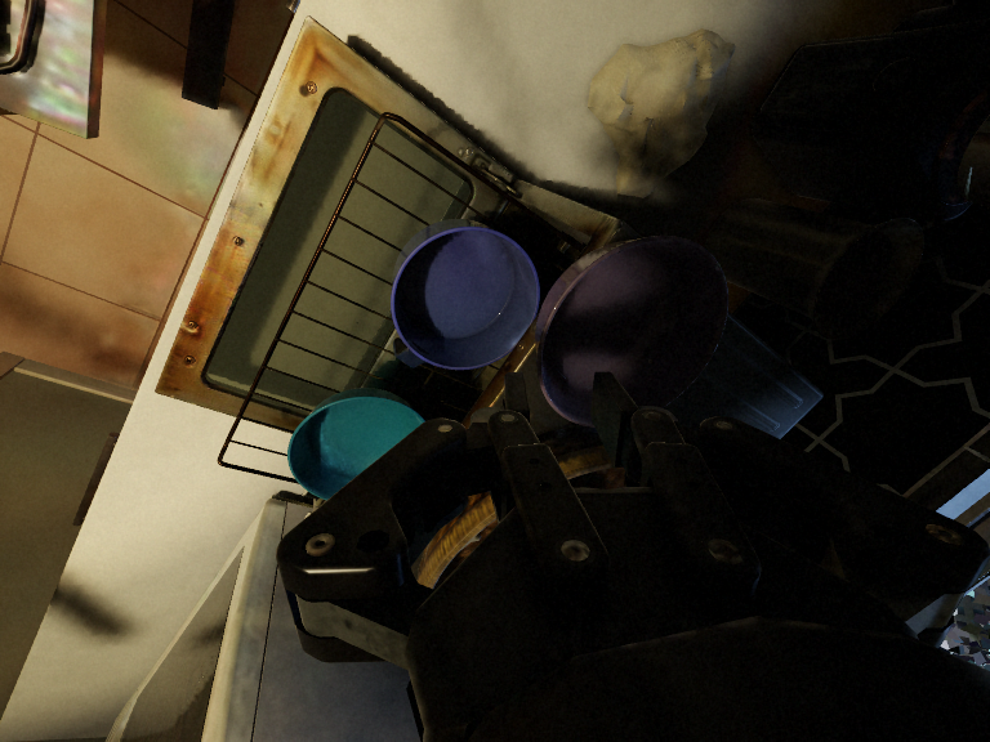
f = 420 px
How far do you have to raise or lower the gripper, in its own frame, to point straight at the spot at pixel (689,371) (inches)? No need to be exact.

Shift 1 inch down.

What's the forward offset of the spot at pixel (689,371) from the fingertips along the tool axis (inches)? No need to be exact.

That'd be 3 inches.

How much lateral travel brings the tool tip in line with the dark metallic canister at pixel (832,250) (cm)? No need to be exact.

32 centimetres to the right.

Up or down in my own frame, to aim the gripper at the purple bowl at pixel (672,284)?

It's up.

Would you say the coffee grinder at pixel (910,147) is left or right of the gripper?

Easy: right.

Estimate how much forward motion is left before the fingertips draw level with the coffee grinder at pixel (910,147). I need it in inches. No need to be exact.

That'd be 10 inches.

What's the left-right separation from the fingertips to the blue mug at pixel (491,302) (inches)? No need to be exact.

Estimate: 1 inch to the left.

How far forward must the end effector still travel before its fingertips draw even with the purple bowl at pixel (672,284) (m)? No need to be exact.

The purple bowl at pixel (672,284): 0.10 metres.

